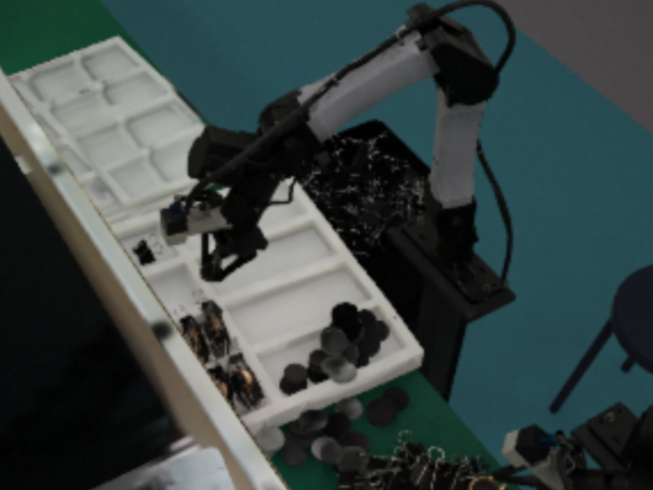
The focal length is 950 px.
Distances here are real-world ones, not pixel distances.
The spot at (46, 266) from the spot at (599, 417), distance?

2.6 ft

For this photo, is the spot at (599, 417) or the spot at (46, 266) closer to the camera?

the spot at (46, 266)

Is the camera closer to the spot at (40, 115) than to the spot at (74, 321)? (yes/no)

no

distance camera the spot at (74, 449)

2.9 ft

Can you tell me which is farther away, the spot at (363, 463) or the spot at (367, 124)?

the spot at (367, 124)

